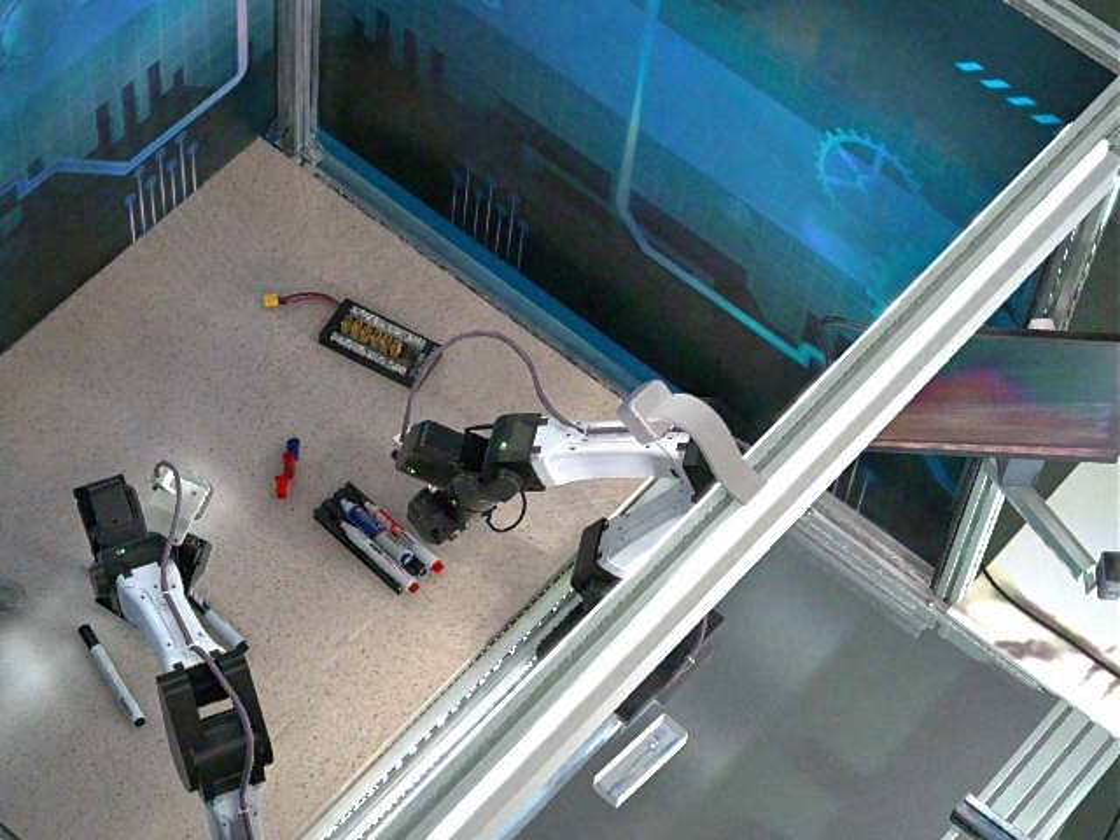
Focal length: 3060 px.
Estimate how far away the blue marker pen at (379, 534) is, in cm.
379.3
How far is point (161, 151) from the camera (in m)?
3.78
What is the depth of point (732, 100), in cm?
334.2
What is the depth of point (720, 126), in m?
3.39
